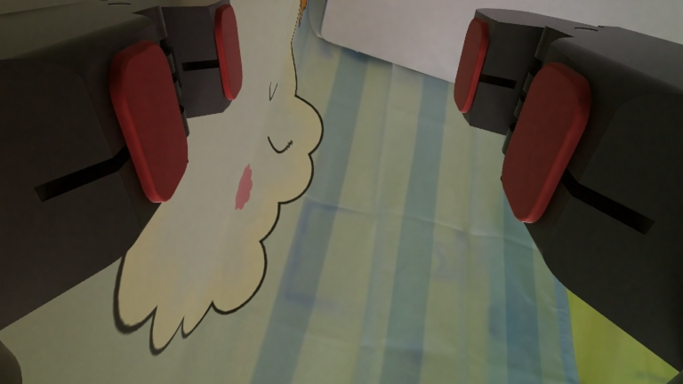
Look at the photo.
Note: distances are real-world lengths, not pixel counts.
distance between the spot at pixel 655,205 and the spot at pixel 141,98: 0.095 m
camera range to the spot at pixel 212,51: 0.122 m
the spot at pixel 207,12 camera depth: 0.115 m
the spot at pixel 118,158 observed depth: 0.068 m
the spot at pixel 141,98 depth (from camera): 0.069 m
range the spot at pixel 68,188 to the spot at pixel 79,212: 0.005 m
